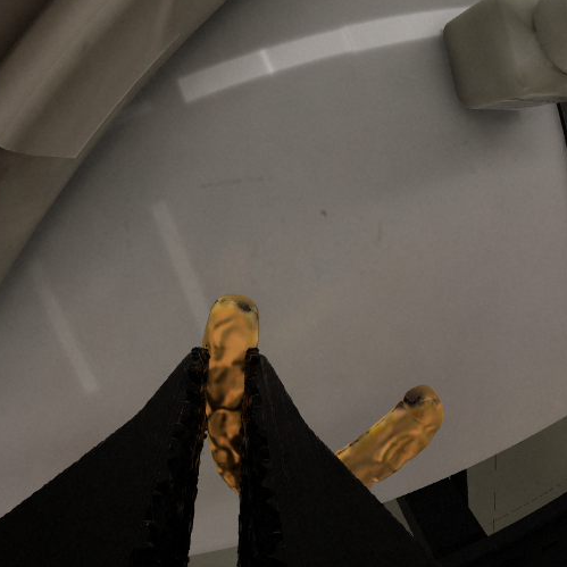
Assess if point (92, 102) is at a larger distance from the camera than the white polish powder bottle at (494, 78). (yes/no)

No

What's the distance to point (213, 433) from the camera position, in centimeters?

9.7 cm

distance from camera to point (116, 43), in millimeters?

72 mm

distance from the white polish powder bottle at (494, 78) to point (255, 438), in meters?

0.147 m

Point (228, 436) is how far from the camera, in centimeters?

9.8 cm

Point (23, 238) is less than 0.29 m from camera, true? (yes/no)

Yes

